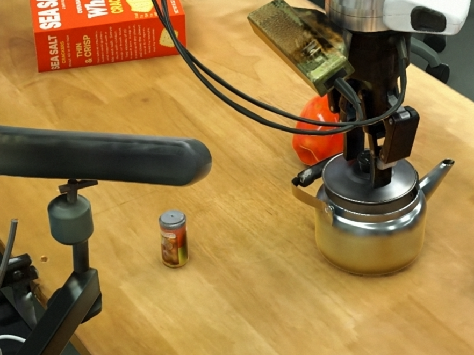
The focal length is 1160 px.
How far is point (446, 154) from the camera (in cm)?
134.6
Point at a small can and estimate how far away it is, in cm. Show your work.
Position in the image: (169, 226)
Opposite edges: (172, 210), (175, 268)
Size in the image = sqrt((175 - 172)^2 + (268 - 210)^2) = 58 px
Physical size ≈ 6.1 cm
Depth = focal length * physical size / size in the image = 1160 * 6.1 / 58 = 122.0 cm
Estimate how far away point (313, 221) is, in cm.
124.5
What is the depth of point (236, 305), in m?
1.132
